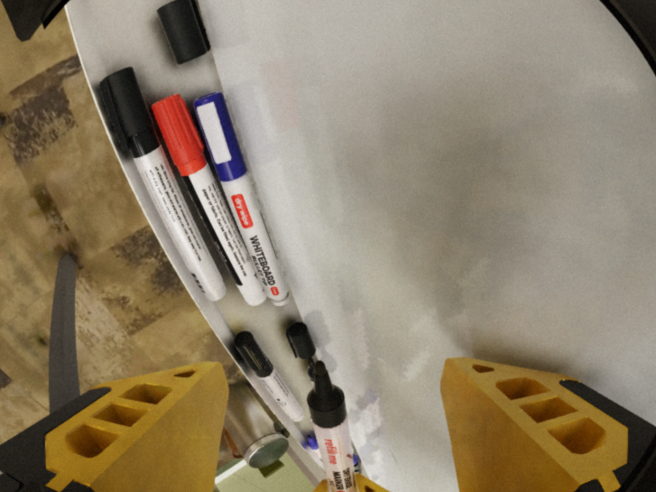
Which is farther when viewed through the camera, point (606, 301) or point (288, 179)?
point (288, 179)

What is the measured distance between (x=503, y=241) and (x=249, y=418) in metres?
1.408

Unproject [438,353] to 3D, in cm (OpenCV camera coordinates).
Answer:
(4.1, 4.0, 11.4)

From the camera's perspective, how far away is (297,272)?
199 millimetres

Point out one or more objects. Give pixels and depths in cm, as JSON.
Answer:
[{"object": "black cap", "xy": [257, 358], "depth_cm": 22.3}, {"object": "whiteboard marker", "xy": [159, 181], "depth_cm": 14.0}]

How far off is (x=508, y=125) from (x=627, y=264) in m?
0.035

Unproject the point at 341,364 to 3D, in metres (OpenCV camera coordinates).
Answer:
(0.010, 0.086, 0.230)

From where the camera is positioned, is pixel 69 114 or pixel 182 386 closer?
pixel 182 386

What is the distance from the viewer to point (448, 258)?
0.281 feet

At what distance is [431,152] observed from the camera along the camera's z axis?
0.072 m

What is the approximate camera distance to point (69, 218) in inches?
29.28

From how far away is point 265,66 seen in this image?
0.108m

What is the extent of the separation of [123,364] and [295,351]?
1099mm

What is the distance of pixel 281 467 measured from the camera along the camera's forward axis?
1.562 metres

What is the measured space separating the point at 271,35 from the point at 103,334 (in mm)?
1177

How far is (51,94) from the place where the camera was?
1.923 feet

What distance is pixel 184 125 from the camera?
13.7 centimetres

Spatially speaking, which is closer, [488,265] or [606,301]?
[606,301]
